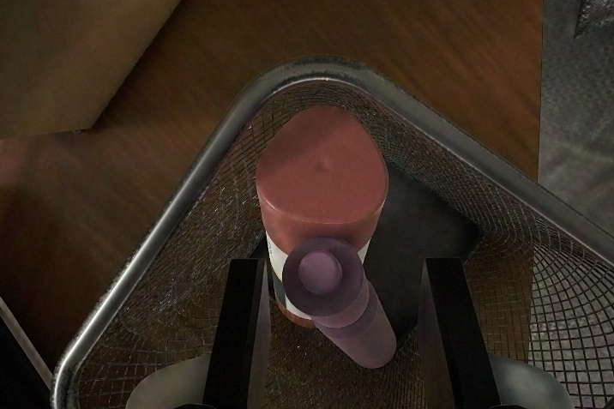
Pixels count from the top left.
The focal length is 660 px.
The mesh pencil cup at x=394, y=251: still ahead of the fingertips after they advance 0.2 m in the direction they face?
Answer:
No
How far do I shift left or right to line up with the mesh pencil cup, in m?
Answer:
0.019 right
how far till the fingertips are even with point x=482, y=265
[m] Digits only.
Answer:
0.083
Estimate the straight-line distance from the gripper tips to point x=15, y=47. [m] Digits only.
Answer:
0.092
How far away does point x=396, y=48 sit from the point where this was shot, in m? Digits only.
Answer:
0.226
